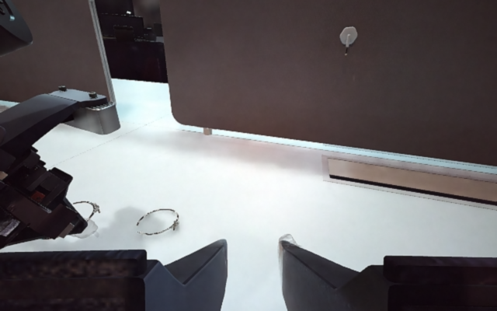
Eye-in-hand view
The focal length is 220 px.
How far is the surface at (x=200, y=209) from the end of the gripper fingers?
A. 0.44 meters
B. 0.24 meters
Answer:
B
Report the distance the surface at (x=357, y=268) lies ahead of the fingertips along the gripper's heading.
A. 0.07 meters
B. 0.10 meters
C. 0.15 meters
Answer:
C
State whether the surface at (x=357, y=268) appears left or right of the gripper.
A. left
B. right
Answer:
B
